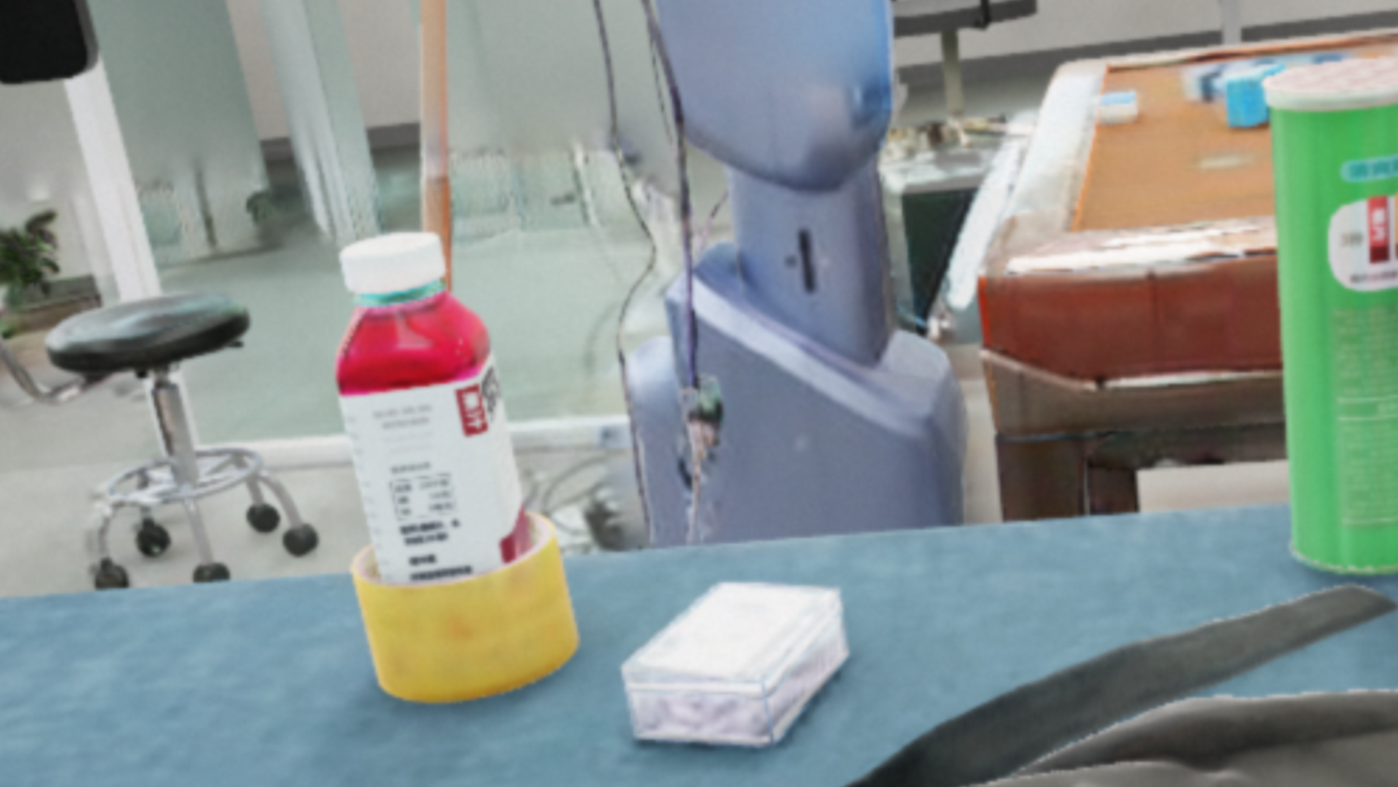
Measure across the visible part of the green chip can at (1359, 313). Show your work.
Real size ≈ 19.3 cm
Edges: (1354, 109), (1366, 574)
Size in pixels = sqrt((1366 - 1354)^2 + (574 - 109)^2) = 465 px
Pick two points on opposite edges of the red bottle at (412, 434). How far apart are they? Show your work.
Real size ≈ 6.6 cm
Edges: (350, 447), (504, 416)
Size in pixels = sqrt((504 - 350)^2 + (447 - 416)^2) = 157 px
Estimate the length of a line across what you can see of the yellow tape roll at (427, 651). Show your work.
Real size ≈ 8.6 cm
Edges: (367, 633), (568, 590)
Size in pixels = sqrt((568 - 367)^2 + (633 - 590)^2) = 206 px
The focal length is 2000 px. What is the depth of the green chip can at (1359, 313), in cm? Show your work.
Distance = focal length * real size / size in pixels = 2000 * 19.3 / 465 = 83.0 cm
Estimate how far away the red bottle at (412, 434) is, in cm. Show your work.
Distance = focal length * real size / size in pixels = 2000 * 6.6 / 157 = 84.1 cm
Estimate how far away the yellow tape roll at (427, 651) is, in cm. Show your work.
Distance = focal length * real size / size in pixels = 2000 * 8.6 / 206 = 83.5 cm
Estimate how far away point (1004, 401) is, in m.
1.443
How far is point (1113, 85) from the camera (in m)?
2.142
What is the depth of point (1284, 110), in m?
0.787
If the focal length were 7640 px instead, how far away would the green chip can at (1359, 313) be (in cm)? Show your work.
Distance = focal length * real size / size in pixels = 7640 * 19.3 / 465 = 317.1 cm
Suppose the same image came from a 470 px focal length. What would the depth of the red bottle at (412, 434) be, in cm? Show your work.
Distance = focal length * real size / size in pixels = 470 * 6.6 / 157 = 19.8 cm
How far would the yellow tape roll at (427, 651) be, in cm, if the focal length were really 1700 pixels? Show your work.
Distance = focal length * real size / size in pixels = 1700 * 8.6 / 206 = 71.0 cm
